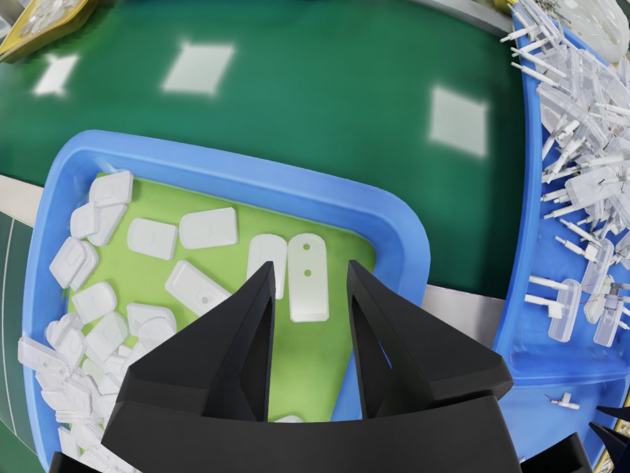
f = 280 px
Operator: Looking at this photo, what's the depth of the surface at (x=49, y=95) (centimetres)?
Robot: About 21.4 centimetres
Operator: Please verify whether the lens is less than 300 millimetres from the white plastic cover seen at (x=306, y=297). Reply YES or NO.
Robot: YES
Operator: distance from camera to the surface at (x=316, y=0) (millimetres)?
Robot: About 228 millimetres
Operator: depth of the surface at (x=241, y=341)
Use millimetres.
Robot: About 60 millimetres
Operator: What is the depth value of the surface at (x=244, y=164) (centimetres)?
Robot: About 13.9 centimetres
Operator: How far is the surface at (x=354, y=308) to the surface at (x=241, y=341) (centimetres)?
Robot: About 5.4 centimetres
